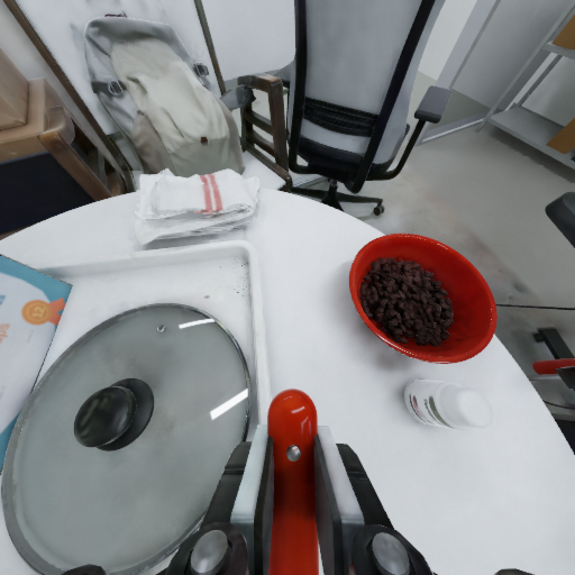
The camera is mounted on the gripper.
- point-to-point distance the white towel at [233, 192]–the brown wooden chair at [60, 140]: 38.5 centimetres
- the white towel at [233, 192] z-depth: 31.7 centimetres
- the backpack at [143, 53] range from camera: 51.6 centimetres
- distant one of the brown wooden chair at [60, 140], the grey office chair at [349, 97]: the grey office chair
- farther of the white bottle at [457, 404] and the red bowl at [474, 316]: the red bowl
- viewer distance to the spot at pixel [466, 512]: 18.9 centimetres
